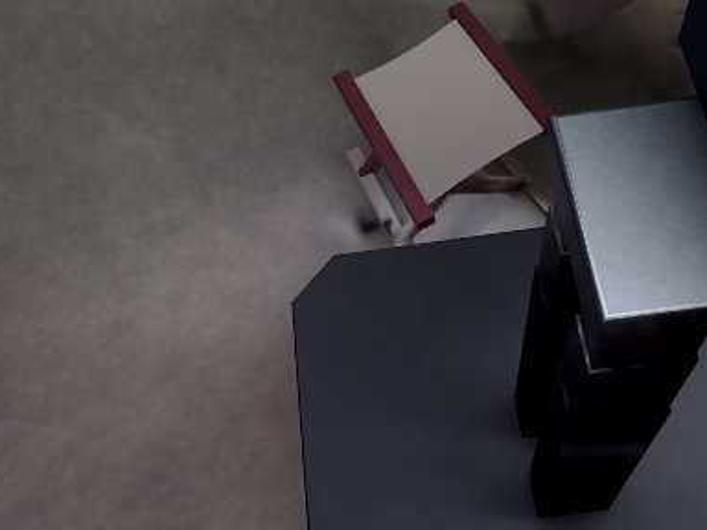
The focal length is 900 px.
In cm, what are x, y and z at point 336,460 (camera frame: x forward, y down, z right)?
(108.1, 23.5, -2.1)

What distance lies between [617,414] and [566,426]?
43mm

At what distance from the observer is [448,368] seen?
3.673 ft

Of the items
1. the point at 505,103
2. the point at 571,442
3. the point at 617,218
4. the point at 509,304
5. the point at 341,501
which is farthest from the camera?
the point at 505,103

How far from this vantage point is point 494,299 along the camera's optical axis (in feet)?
3.795

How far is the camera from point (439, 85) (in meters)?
1.336

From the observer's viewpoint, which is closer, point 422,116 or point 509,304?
point 509,304

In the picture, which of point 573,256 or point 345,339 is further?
point 345,339

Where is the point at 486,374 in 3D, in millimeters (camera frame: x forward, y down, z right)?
(1111, 135, 164)

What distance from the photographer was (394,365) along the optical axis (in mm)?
1129

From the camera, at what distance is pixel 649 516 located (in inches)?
39.93

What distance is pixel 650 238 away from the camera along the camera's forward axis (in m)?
0.552

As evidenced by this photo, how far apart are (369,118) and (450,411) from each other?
46.2 centimetres

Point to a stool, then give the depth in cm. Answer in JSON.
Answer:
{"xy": [424, 109], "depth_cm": 132.1}

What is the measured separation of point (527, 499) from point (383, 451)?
0.574 feet

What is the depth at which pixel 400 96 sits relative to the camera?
1336mm

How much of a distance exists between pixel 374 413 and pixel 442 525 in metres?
0.156

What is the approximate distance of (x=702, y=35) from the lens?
0.574 metres
